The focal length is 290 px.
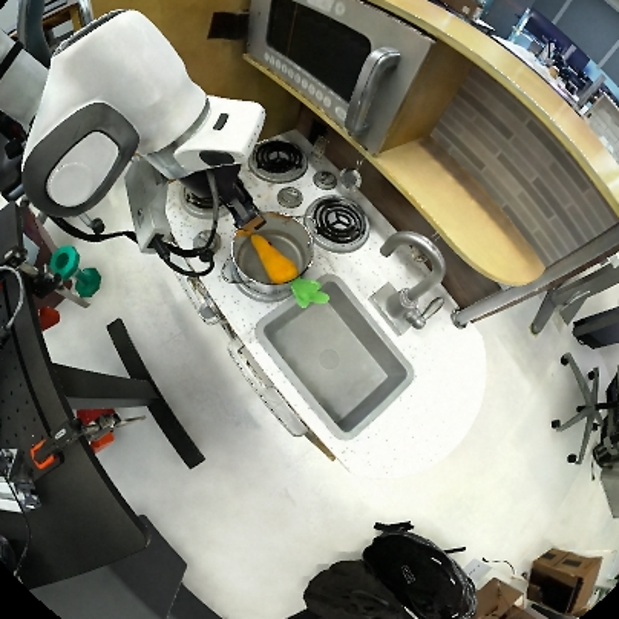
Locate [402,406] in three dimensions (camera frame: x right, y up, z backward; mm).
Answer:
(161, -174, -478)

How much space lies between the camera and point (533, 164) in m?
0.25

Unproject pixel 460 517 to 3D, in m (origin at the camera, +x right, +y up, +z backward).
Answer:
(0.646, -0.937, -0.940)

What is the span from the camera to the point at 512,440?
3.537 feet

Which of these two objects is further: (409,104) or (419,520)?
(419,520)

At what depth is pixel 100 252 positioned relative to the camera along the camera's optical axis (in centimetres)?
100.5

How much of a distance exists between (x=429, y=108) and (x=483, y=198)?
14.3 centimetres

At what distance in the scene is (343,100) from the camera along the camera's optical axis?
0.29 metres

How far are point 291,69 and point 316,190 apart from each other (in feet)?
0.94

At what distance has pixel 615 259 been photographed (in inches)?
28.05

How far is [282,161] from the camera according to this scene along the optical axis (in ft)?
1.85

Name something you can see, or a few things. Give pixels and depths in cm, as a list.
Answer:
- orange carrot (276,273): 44.4 cm
- backpack (437,572): 59.1 cm
- microwave door (314,26): 23.3 cm

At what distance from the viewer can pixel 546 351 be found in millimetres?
1258

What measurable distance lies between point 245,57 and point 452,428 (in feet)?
2.51

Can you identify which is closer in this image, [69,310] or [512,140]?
[512,140]

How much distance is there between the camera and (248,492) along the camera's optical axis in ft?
2.86

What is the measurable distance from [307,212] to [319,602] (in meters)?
1.17

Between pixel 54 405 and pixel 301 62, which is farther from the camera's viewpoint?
pixel 301 62
